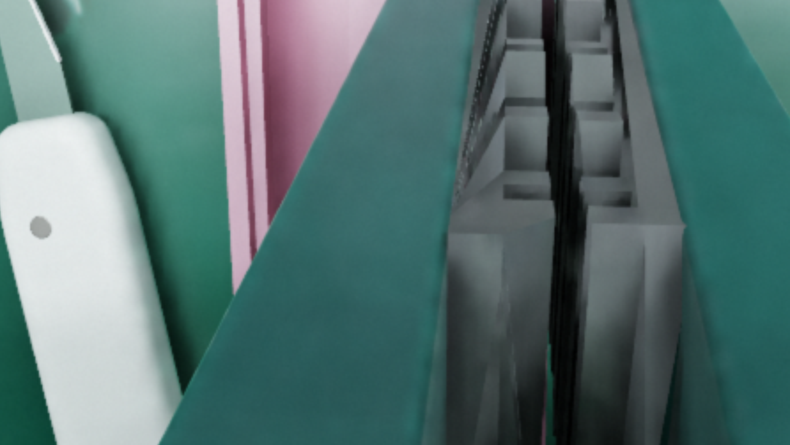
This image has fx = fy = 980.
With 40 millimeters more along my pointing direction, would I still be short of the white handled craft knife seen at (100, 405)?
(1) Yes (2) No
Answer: (2) No
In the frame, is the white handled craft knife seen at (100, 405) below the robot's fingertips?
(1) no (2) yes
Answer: (2) yes
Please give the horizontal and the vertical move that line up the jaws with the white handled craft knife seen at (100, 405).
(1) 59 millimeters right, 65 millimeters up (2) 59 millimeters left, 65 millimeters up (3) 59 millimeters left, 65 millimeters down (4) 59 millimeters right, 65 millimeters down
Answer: (3) 59 millimeters left, 65 millimeters down
